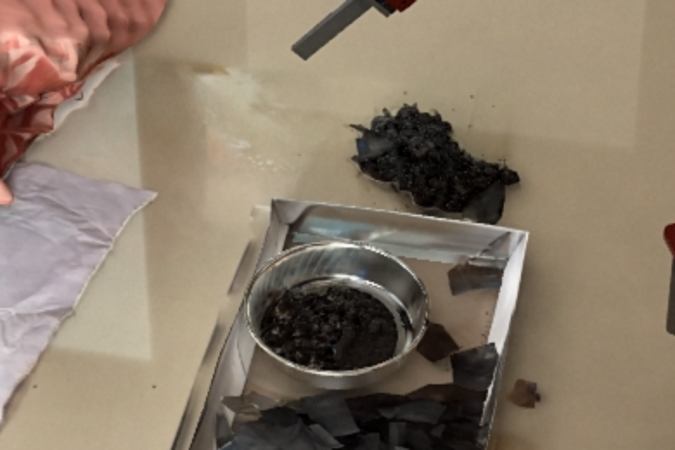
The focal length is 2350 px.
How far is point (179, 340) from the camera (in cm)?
270.7
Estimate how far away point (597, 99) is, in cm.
296.6
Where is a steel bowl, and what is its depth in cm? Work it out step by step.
Location: (347, 263)
Endpoints: (242, 315), (430, 315)
Size in pixels = 430 − 242 = 188 px
Actual size ≈ 21.2 cm
Distance from the camera = focal length × actual size / size in pixels = 2350 × 21.2 / 188 = 265.0 cm
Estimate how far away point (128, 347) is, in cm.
270.6
